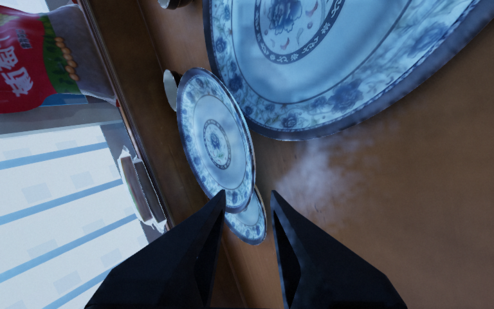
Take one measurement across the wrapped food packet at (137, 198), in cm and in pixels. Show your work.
Physical size ≈ 13.6 cm
Edge pixels: (121, 153), (147, 224)
Apparent size = √((147 - 121)² + (224 - 153)²) = 76 px
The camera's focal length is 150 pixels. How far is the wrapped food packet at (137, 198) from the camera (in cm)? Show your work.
Depth = focal length · physical size / apparent size = 150 · 13.6 / 76 = 26.8 cm
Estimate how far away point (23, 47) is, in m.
0.23
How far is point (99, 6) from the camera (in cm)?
26.7
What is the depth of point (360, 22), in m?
0.08
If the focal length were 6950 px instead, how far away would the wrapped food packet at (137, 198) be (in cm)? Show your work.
Depth = focal length · physical size / apparent size = 6950 · 13.6 / 76 = 1243.7 cm
